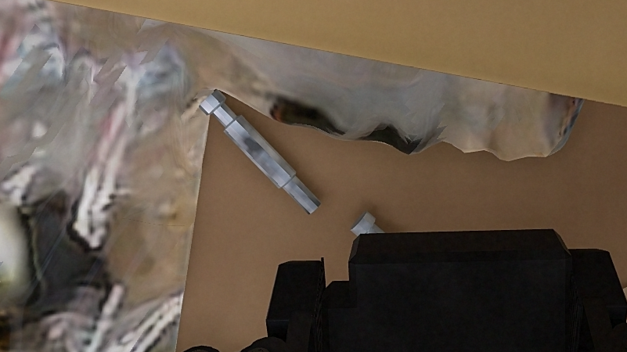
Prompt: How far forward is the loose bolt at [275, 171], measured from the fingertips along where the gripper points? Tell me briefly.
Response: 4.7 centimetres.

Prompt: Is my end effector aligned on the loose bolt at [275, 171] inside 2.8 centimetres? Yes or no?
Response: no

